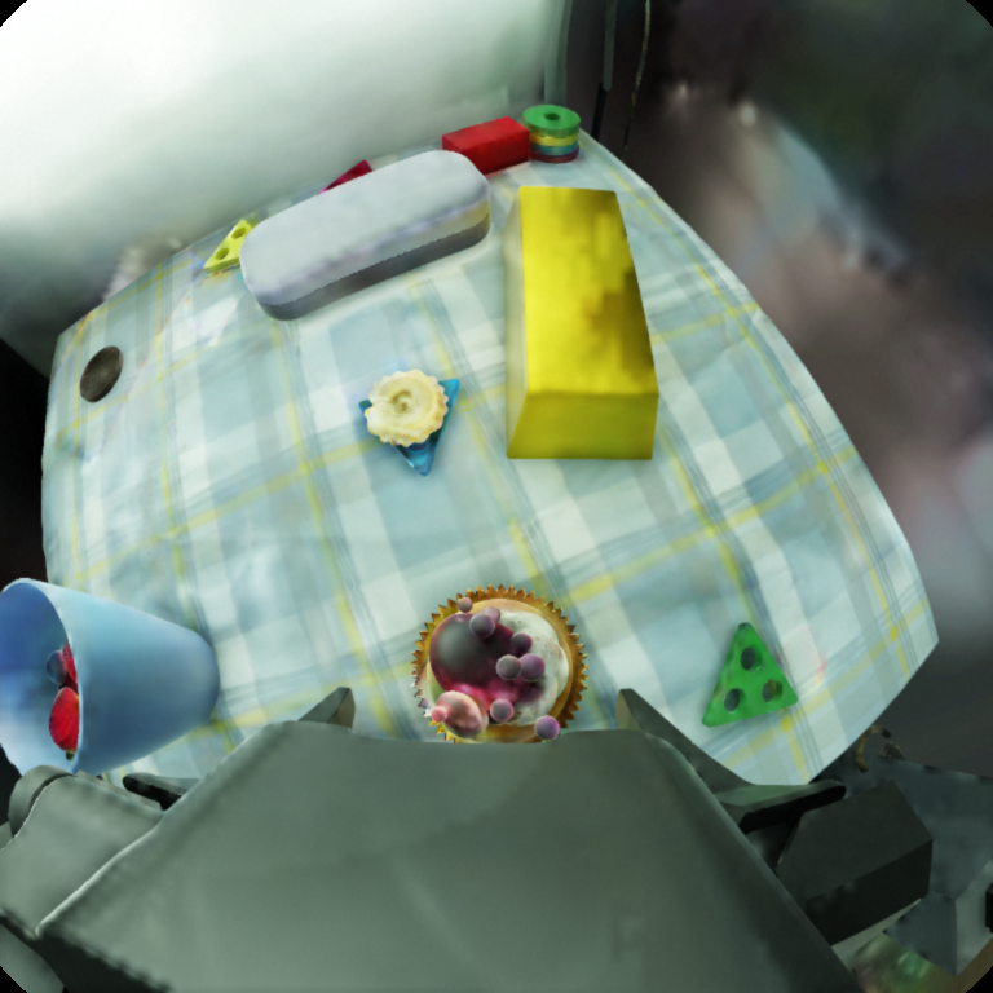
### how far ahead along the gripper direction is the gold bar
0.108 meters

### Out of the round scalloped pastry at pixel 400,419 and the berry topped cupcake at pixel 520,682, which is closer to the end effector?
the berry topped cupcake

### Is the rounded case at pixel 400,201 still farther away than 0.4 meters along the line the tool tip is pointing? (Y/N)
N

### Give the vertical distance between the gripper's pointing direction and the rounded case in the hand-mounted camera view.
0.199 meters up

